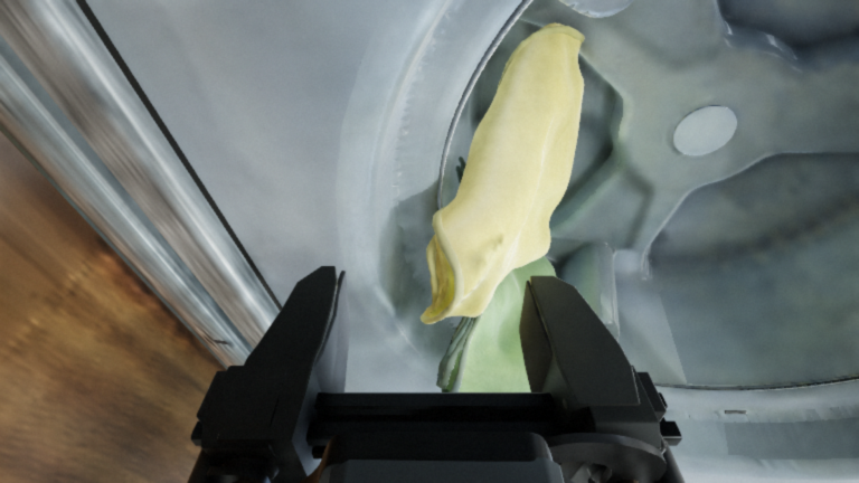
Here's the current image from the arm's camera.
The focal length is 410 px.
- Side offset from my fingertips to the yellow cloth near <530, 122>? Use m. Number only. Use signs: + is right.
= 0.034
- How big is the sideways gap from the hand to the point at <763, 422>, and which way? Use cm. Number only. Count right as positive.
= 16.8
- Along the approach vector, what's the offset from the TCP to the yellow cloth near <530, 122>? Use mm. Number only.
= 50
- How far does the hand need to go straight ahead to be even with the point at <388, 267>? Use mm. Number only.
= 26
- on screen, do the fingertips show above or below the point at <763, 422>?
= above
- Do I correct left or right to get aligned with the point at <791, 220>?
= right
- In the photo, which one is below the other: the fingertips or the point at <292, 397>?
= the point at <292, 397>
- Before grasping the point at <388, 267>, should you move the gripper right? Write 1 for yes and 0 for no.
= 0
